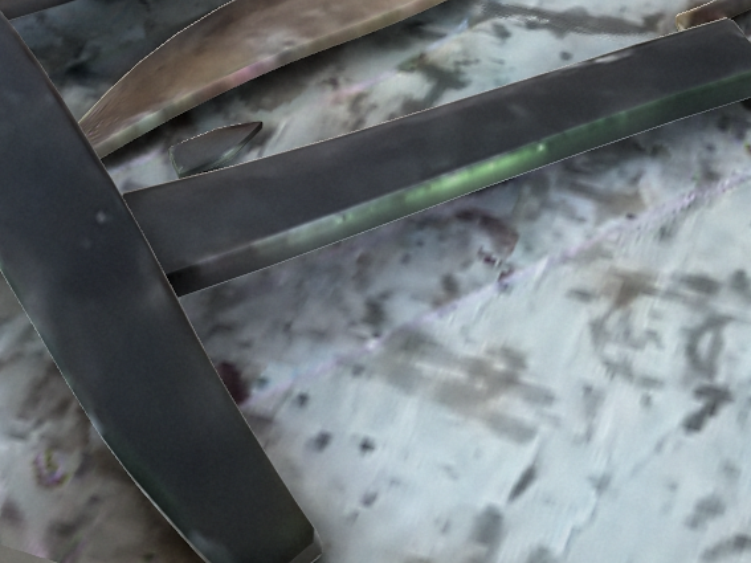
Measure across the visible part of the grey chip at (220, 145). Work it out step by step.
Physical size ≈ 3.9 cm
Opposite edges: (172, 165), (260, 129)
Size in the image = sqrt((260 - 172)^2 + (165 - 129)^2) = 95 px
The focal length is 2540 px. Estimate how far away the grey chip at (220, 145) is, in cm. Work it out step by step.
Depth = focal length * physical size / size in the image = 2540 * 3.9 / 95 = 104.3 cm
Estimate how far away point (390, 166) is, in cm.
95.2
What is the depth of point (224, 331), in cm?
94.5
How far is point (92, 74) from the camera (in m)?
1.045
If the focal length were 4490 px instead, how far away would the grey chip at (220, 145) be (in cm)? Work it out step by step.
Depth = focal length * physical size / size in the image = 4490 * 3.9 / 95 = 184.3 cm
